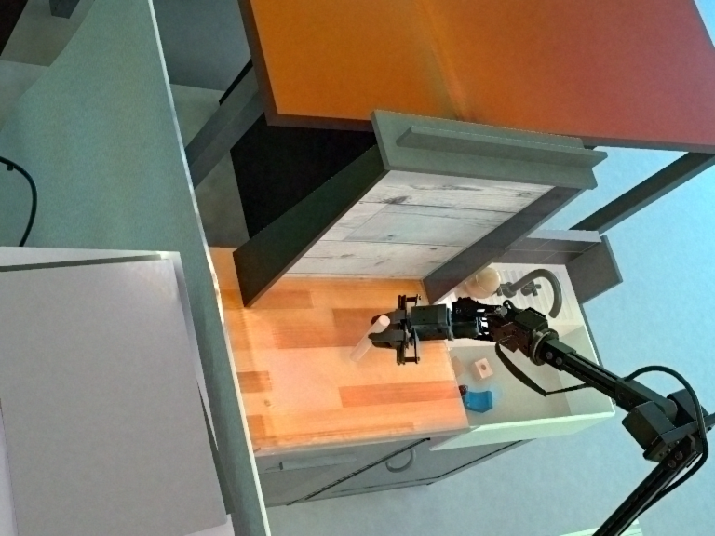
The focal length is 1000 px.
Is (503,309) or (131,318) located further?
(503,309)

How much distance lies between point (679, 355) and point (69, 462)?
218.9cm

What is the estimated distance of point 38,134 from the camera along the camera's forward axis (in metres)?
1.62

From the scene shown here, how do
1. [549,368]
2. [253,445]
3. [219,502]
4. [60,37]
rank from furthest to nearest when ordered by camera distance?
[60,37] > [549,368] > [253,445] > [219,502]

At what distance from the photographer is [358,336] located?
1464 millimetres

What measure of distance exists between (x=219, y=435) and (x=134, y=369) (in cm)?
16.3

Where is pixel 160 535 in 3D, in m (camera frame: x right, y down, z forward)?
(-0.193, 0.262, 0.977)

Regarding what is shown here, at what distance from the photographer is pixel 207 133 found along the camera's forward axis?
1.52 m

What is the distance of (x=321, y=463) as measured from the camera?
4.988ft

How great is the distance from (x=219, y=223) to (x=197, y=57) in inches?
16.87

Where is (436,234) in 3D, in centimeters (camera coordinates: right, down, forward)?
(11.2, -4.8, 142.2)

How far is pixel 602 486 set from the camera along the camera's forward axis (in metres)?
2.40

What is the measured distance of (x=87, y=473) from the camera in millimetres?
964

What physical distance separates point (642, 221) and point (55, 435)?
2.35 m

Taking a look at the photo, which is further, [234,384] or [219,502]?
[234,384]

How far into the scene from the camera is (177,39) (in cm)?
225.8

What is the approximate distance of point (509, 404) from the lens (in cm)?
170.9
